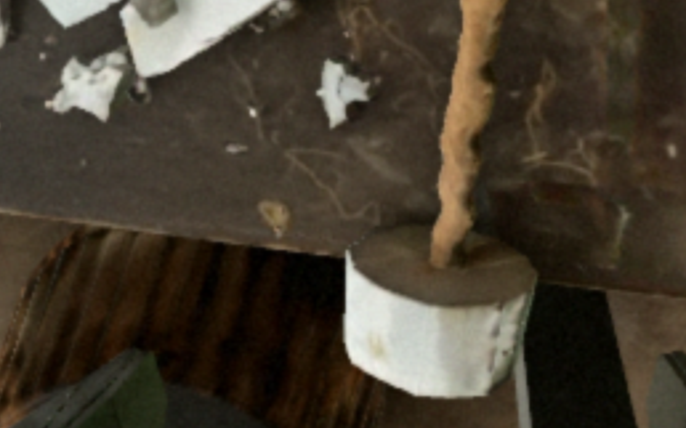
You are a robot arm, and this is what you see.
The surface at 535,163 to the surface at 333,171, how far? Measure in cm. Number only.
6.9
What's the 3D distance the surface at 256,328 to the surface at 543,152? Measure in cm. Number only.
45.3
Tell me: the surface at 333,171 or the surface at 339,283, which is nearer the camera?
surface at 333,171
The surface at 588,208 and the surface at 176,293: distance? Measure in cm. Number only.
46.8
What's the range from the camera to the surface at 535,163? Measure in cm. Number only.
41.8
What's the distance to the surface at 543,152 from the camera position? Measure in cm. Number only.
41.6
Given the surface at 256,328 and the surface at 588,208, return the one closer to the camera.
surface at 588,208
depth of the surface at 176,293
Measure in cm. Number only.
84.6
